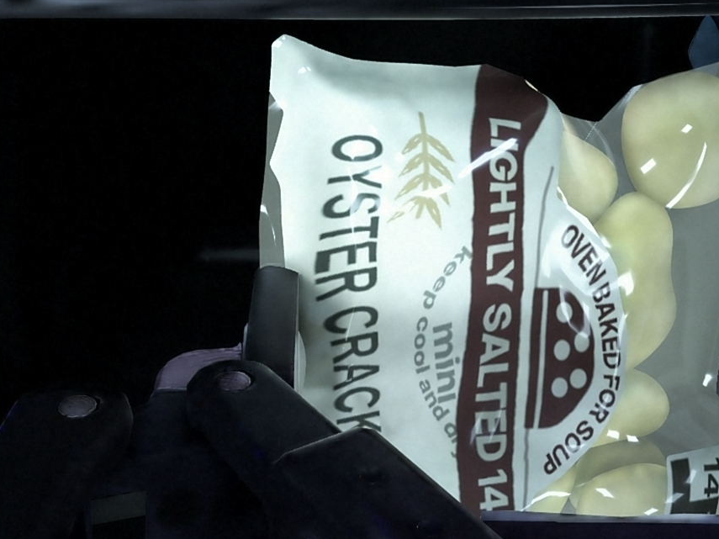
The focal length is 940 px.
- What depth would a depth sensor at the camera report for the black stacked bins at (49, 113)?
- Somewhere near 22 cm.
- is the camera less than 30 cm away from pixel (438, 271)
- Yep
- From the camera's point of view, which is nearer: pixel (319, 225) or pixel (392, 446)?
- Should be pixel (392, 446).
